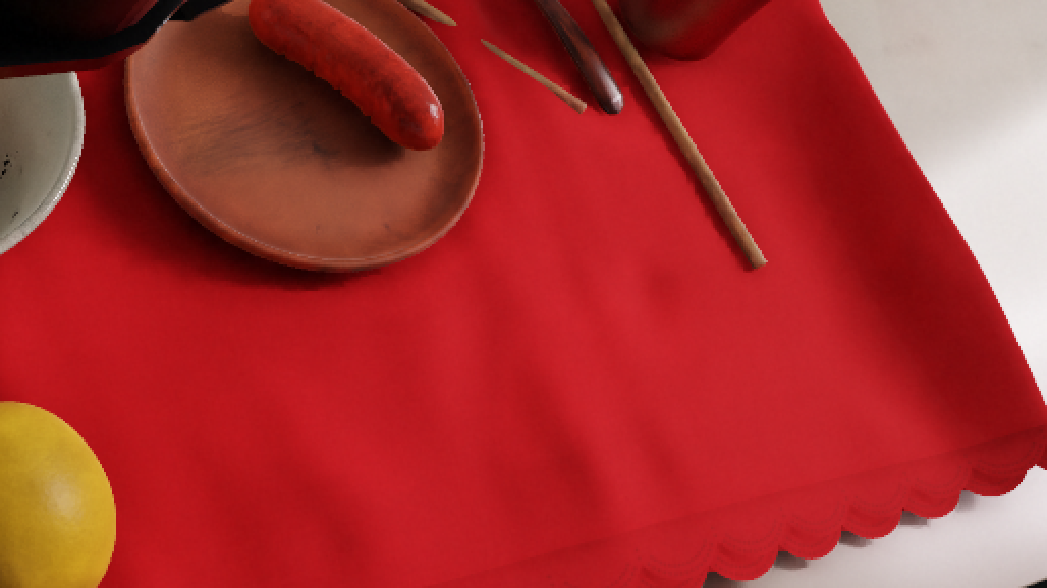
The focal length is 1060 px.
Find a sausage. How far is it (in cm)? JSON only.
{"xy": [337, 45], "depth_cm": 42.7}
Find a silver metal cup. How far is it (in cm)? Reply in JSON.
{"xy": [689, 1], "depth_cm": 50.8}
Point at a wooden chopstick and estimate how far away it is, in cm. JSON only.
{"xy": [707, 184], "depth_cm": 50.3}
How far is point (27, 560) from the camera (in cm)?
27.5
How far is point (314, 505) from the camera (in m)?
0.357
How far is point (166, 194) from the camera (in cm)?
40.0
